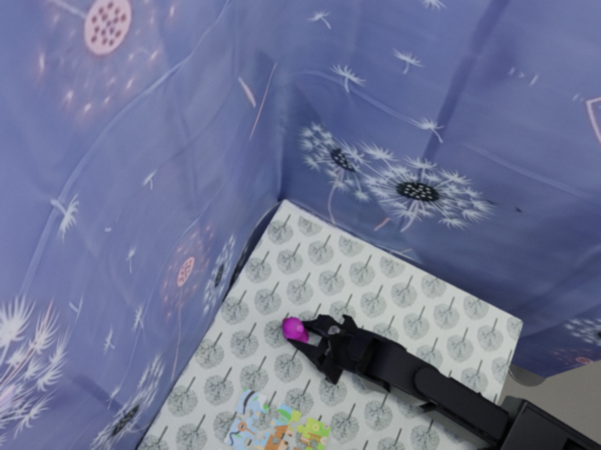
Q: Distance of the magenta toy at column 300, row 332 relative to the spot at column 303, row 437? Answer in inches. Round it. Return JSON.
A: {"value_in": 7}
Q: Compare the depth of the spot at column 564, row 373 and the spot at column 265, row 441. Which is farther? Return JSON.
A: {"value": "spot at column 564, row 373"}
Q: What's the camera depth reading for the magenta toy at column 300, row 332? Answer in inches. Round it. Return JSON.
A: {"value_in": 37}
Q: Let me know the depth of the spot at column 396, row 380. Answer in inches. Round it. Return JSON.
A: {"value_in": 33}
Q: What depth does the camera see the spot at column 303, row 437 at? Answer in inches. Round it. Return JSON.
A: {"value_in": 37}
Q: how far away is the spot at column 250, row 421 from the camera in this shot
Answer in inches. Round it. Return JSON.
A: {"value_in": 37}
